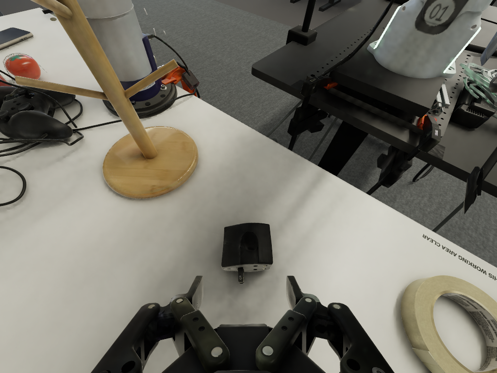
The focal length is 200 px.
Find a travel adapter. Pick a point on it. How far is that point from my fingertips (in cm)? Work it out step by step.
Where the fingertips would meet: pixel (245, 280), depth ≈ 19.8 cm
Travel adapter: pixel (240, 246), depth ≈ 23.6 cm
Forward = object depth − fingertip depth = 23.6 − 19.8 = 3.8 cm
Right of the fingertips ≈ -0.6 cm
Down from the fingertips ≈ -2.3 cm
Total distance = √(forward² + right² + down²) = √(3.8² + (-0.6)² + (-2.3)²) = 4.5 cm
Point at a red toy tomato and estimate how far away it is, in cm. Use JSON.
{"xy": [23, 67], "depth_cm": 44.5}
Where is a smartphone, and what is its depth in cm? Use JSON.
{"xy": [8, 38], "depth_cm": 57.4}
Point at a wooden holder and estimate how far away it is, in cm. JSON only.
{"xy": [165, 165], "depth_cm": 34.0}
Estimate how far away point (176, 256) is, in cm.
27.4
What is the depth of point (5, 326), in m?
0.226
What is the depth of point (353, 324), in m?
0.119
